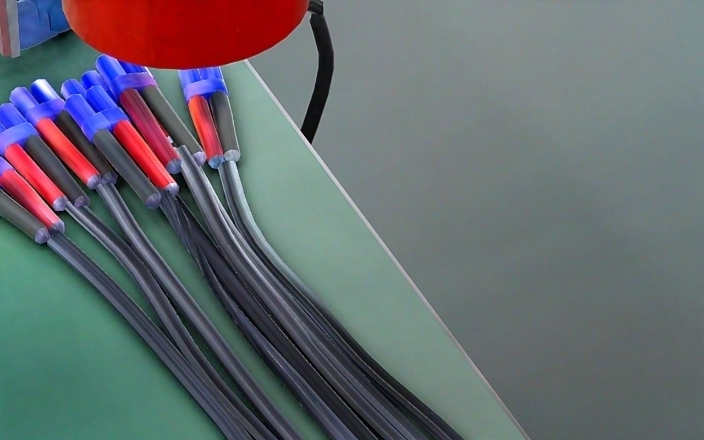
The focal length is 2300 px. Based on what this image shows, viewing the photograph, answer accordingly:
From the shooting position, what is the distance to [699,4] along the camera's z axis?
2.254 metres

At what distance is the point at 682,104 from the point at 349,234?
1.302 meters

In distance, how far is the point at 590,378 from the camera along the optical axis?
73.57 inches

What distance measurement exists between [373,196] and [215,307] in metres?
1.194

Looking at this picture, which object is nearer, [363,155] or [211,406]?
[211,406]

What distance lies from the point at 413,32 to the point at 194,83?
1.299m

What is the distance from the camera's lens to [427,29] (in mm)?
2221

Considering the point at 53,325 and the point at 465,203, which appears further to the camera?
the point at 465,203

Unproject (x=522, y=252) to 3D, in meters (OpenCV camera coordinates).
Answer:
(0.147, 0.028, 1.982)

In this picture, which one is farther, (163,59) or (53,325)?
(53,325)

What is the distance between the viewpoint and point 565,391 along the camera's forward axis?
1.858 metres

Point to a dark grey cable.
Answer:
[193, 247]

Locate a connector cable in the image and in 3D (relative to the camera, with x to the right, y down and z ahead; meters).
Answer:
(121, 78), at (-0.092, -0.056, 0.917)

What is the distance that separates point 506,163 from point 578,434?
33.5cm

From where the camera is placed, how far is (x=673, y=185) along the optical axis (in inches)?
80.71

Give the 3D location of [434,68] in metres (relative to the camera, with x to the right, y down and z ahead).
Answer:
(0.078, -0.143, 2.175)

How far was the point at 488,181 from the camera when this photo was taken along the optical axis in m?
2.052

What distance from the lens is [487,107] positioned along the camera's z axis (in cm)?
213.1

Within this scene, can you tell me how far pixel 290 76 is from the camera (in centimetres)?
216.5
